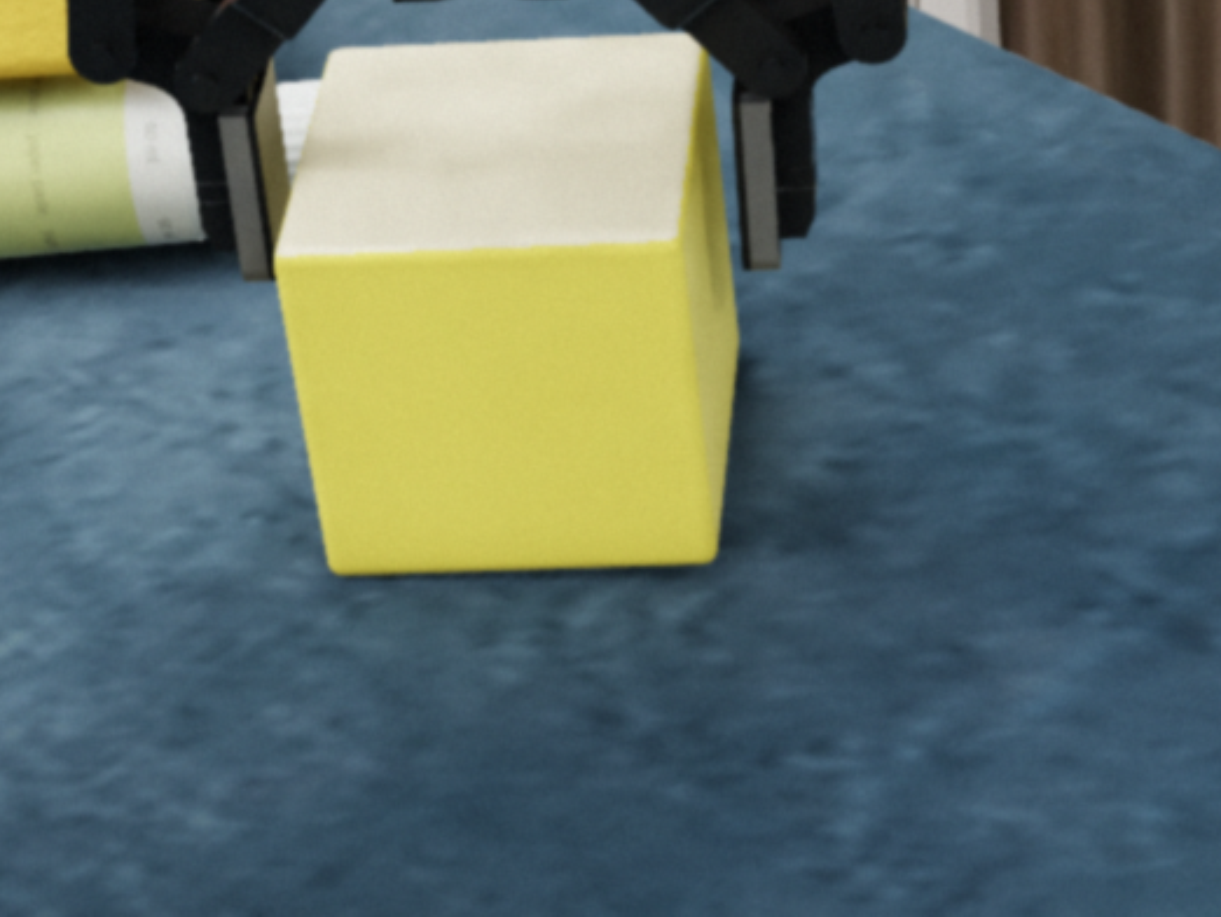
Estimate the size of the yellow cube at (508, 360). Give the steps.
Actual span ≈ 9.9 cm
Opposite edges: (494, 42), (518, 570)
Span in the image = sqrt((518 - 494)^2 + (570 - 42)^2) = 529 px
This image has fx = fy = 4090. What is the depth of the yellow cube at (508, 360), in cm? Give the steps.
Depth = focal length * actual span / span in the image = 4090 * 9.9 / 529 = 76.5 cm
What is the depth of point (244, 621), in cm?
75.0
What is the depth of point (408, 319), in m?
0.72
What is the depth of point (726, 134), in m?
0.87
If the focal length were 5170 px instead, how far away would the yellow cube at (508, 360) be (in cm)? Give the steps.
Depth = focal length * actual span / span in the image = 5170 * 9.9 / 529 = 96.8 cm
